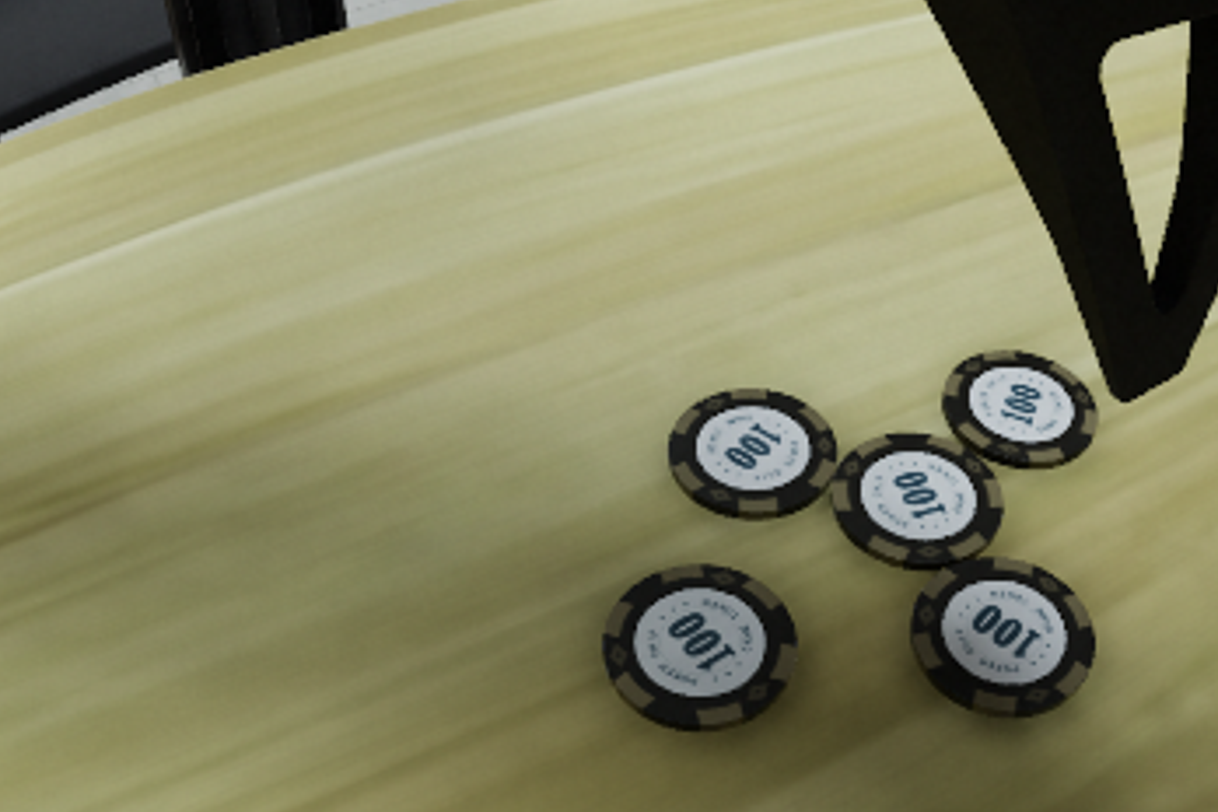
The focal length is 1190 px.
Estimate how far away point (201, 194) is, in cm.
35.1
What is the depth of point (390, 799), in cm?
21.5
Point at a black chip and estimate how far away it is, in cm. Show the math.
Location: (701, 652)
Opposite edges: (602, 647), (797, 647)
Size in pixels = 797 − 602 = 195 px
Actual size ≈ 4.0 cm
Depth = focal length × actual size / size in pixels = 1190 × 4.0 / 195 = 24.4 cm
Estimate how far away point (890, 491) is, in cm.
27.3
